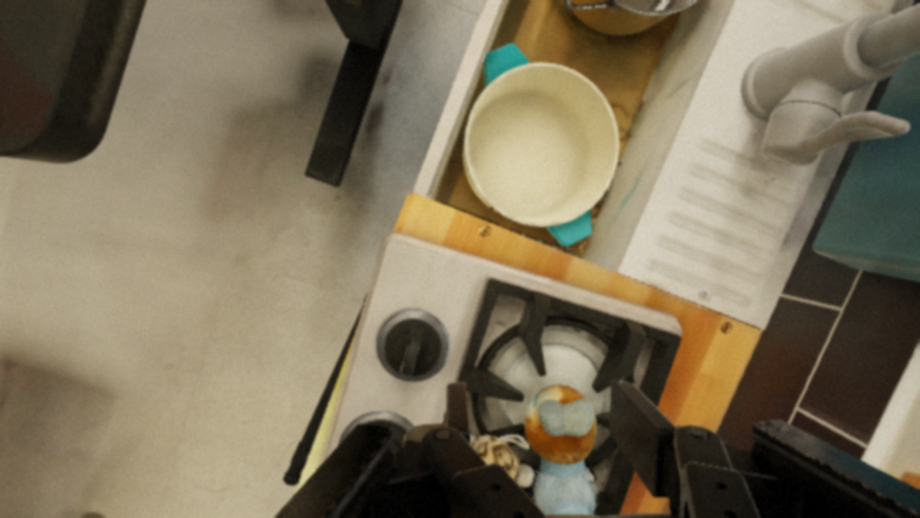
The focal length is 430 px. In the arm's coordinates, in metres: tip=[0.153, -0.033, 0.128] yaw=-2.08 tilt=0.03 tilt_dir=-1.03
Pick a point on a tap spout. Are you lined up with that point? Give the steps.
Tap spout: at (880, 48)
Where the gripper would land: (494, 317)
Offset right in the picture ~ 0.187 m
Offset up in the picture ~ 0.157 m
Picture right, in the arm's axes = (cos(yaw), sin(yaw)) = (cos(-2.08), sin(-2.08)) = (-0.487, -0.873)
Picture up, in the arm's axes = (-sin(yaw), cos(yaw)) = (0.873, -0.487)
Move = offset right * picture right + offset up * picture up = 0.187 * (-0.487, -0.873) + 0.157 * (0.873, -0.487) = (0.046, -0.240) m
Target = tip + move = (0.153, -0.033) + (0.046, -0.240) = (0.199, -0.273) m
Distance to move = sqrt(0.046**2 + (-0.240)**2) = 0.244 m
Lined up (within 0.02 m)? 0.244 >= 0.02, so no
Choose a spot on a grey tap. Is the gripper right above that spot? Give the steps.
Grey tap: at (788, 147)
Where the gripper would land: (494, 317)
Offset right in the picture ~ 0.166 m
Offset up in the picture ~ 0.112 m
Picture right, in the arm's axes = (cos(yaw), sin(yaw)) = (cos(-2.08), sin(-2.08)) = (-0.487, -0.873)
Picture up, in the arm's axes = (-sin(yaw), cos(yaw)) = (0.873, -0.487)
Move = offset right * picture right + offset up * picture up = 0.166 * (-0.487, -0.873) + 0.112 * (0.873, -0.487) = (0.017, -0.199) m
Target = tip + move = (0.153, -0.033) + (0.017, -0.199) = (0.170, -0.232) m
Distance to move = sqrt(0.017**2 + (-0.199)**2) = 0.200 m
Lined up (within 0.02 m)? 0.200 >= 0.02, so no
